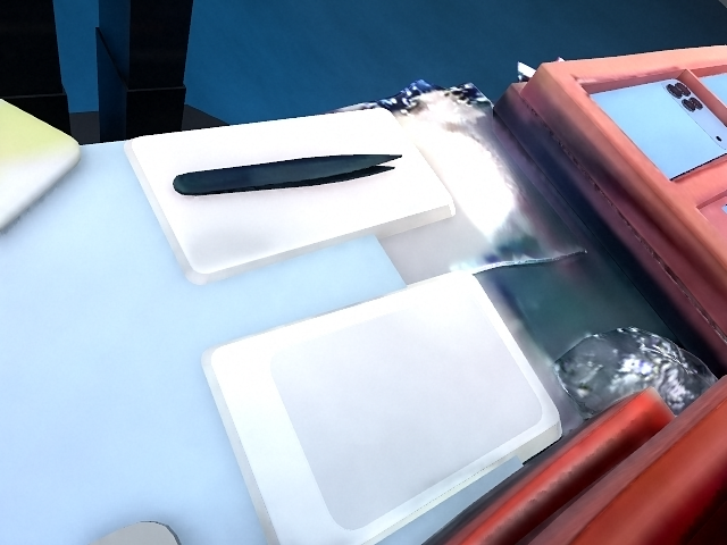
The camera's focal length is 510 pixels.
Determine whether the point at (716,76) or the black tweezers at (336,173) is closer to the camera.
The black tweezers at (336,173)

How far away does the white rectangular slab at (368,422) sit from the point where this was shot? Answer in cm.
Approximately 19.3 centimetres

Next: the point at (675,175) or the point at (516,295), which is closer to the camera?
The point at (516,295)

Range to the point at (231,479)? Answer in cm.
Approximately 17.3 centimetres

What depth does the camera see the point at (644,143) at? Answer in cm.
Approximately 34.5 centimetres

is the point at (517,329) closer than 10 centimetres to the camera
No

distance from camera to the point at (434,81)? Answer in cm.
Approximately 174.4 centimetres

